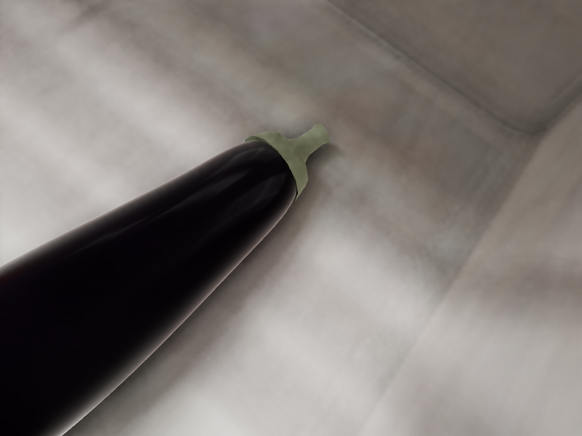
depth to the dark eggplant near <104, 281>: 13.6 cm
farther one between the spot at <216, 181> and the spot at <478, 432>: The spot at <216, 181>
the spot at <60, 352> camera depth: 12.9 cm
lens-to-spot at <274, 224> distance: 17.7 cm
